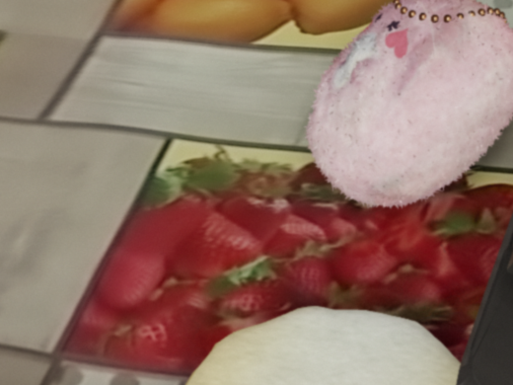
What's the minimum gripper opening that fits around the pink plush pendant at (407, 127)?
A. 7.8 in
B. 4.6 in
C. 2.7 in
C. 2.7 in

